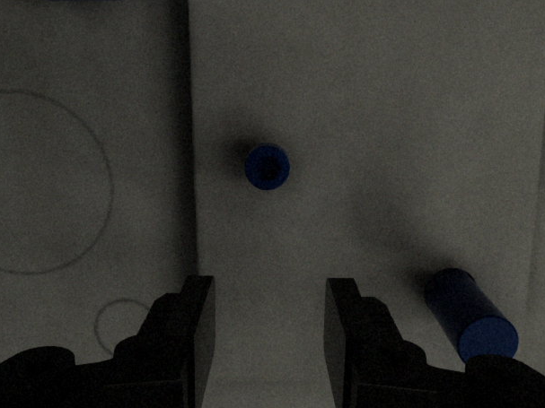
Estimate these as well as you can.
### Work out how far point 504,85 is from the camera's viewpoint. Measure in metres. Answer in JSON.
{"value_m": 0.180}

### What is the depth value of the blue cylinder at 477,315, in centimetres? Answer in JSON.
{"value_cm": 16.0}

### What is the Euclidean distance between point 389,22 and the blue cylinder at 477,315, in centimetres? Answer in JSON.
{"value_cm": 8.6}

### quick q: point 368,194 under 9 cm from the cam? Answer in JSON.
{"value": false}

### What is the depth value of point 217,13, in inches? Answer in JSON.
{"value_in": 6.9}

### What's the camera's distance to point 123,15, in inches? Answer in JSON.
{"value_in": 7.4}

